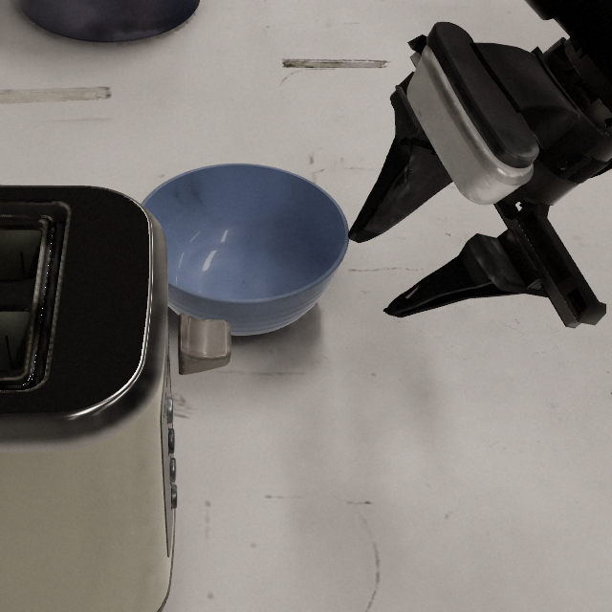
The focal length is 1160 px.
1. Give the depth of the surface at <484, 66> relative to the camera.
491 millimetres.
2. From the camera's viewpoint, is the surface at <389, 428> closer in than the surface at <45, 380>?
No.
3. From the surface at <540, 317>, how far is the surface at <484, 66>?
296 millimetres.
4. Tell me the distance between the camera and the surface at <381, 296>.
762 millimetres.
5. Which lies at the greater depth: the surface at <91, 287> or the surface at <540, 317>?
The surface at <540, 317>.
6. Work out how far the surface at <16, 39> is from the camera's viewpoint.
966 millimetres.
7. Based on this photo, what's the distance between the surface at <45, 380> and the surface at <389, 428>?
283 millimetres.
